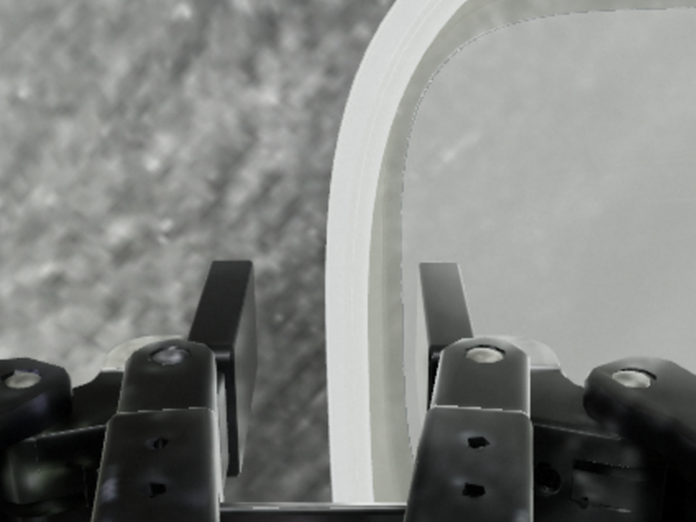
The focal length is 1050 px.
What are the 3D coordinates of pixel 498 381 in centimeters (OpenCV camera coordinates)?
(1.9, 1.5, 13.2)

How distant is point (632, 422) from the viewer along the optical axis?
0.127m

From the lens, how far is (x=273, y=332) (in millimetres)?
231

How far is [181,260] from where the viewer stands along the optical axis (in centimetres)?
22.5

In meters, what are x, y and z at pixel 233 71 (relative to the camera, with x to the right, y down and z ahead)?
(-0.024, -0.039, 0.218)

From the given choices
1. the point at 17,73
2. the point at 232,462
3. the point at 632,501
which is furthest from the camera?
the point at 17,73

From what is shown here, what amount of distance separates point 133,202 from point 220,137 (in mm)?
23

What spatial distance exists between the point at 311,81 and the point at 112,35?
41 mm

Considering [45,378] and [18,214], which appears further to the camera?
[18,214]

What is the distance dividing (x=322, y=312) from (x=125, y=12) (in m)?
0.076

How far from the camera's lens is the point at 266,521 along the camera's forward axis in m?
0.110

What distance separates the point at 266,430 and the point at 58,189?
0.070 meters

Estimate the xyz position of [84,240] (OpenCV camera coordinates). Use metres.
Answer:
(-0.055, -0.004, 0.221)

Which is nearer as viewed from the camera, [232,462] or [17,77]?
[232,462]

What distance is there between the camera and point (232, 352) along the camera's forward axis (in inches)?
5.85

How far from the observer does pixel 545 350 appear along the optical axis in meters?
0.153

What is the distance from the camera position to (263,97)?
0.220 metres

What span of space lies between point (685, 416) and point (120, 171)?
0.440ft

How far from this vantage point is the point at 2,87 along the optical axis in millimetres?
212

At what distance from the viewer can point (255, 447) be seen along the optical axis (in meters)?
0.236

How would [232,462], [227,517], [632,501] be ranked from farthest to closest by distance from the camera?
[232,462]
[632,501]
[227,517]

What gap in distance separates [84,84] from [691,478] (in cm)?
14.2

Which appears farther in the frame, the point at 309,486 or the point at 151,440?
the point at 309,486
